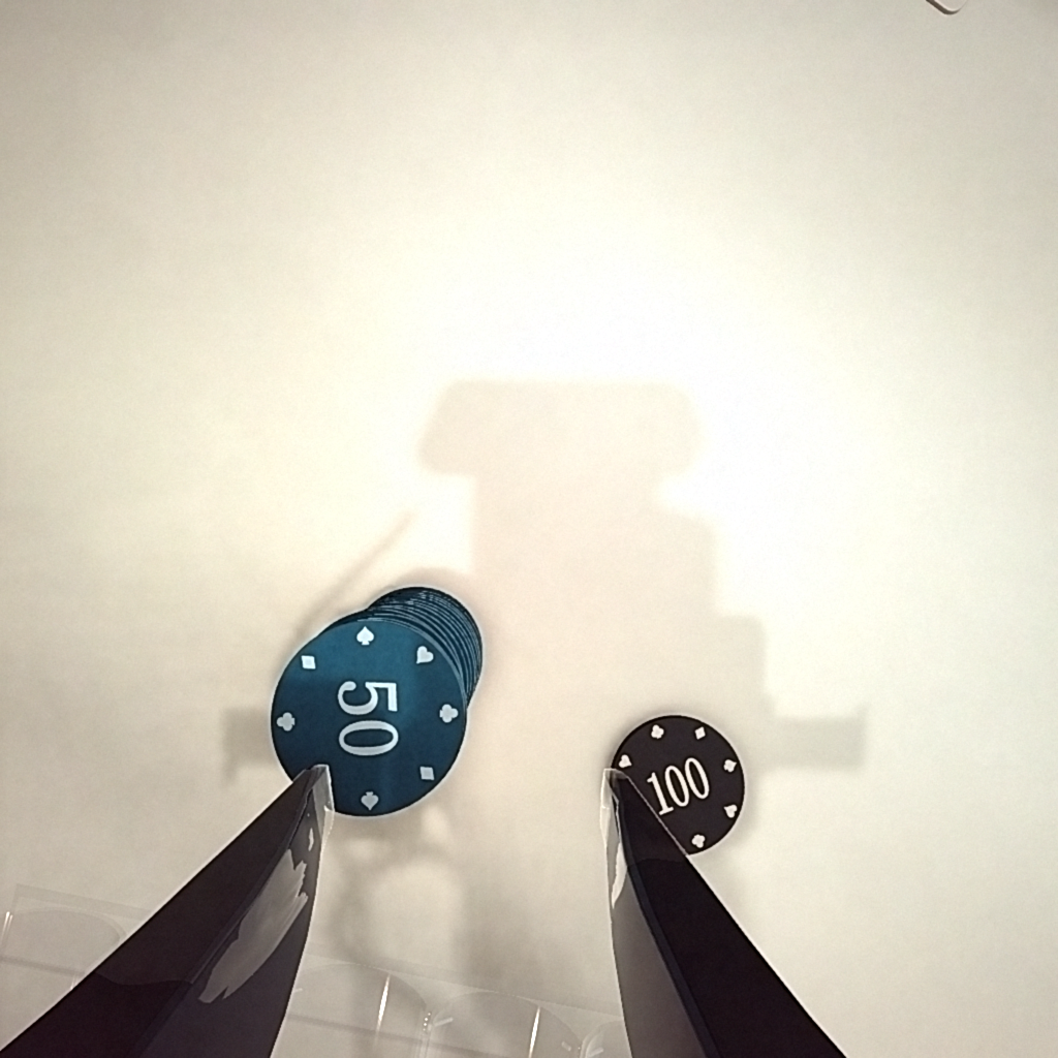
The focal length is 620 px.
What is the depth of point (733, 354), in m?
0.19
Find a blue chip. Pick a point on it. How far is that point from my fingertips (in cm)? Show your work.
Where the fingertips would meet: pixel (470, 800), depth ≈ 10.1 cm
Blue chip: pixel (377, 744), depth ≈ 12.3 cm
Forward = object depth - fingertip depth = 12.3 - 10.1 = 2.2 cm
Right of the fingertips ≈ -2.1 cm
Down from the fingertips ≈ -0.2 cm
Total distance = √(forward² + right² + down²) = √(2.2² + (-2.1)² + (-0.2)²) = 3.0 cm
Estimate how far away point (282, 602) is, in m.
0.18
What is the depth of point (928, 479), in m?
0.19
